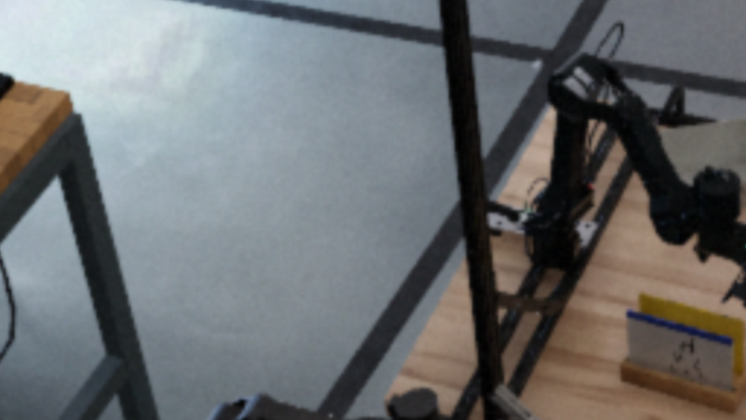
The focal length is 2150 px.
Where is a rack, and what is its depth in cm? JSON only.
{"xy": [735, 392], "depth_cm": 307.0}
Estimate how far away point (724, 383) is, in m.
3.07
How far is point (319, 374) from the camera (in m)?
4.49
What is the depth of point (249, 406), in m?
2.89
